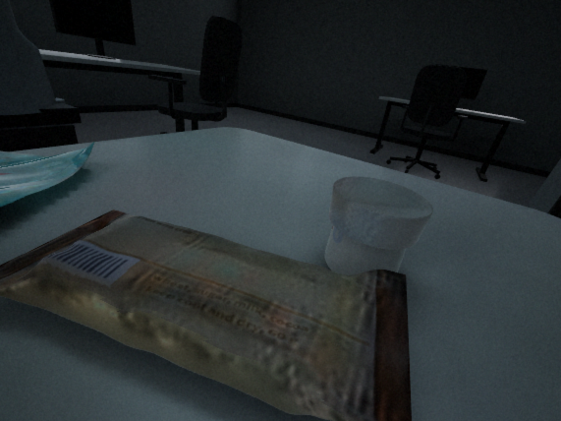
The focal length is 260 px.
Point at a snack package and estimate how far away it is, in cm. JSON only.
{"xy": [260, 313], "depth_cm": 9.8}
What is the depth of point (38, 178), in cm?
21.0
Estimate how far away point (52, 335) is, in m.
0.11
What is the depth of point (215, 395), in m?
0.10
